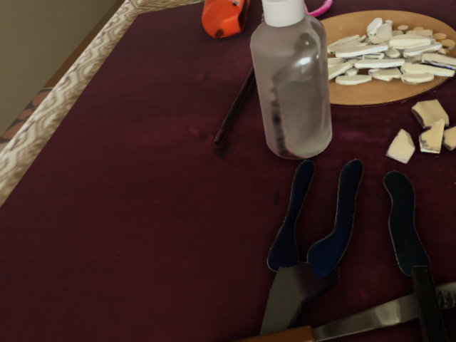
> Estimate how far from the lens the clear bottle at (285, 88) is.
12.6 inches
> What gripper opening do I need for the clear bottle at (285, 88)?
2.3 inches
> Report the depth value at the white petal-shaped tile at (356, 50).
17.4 inches
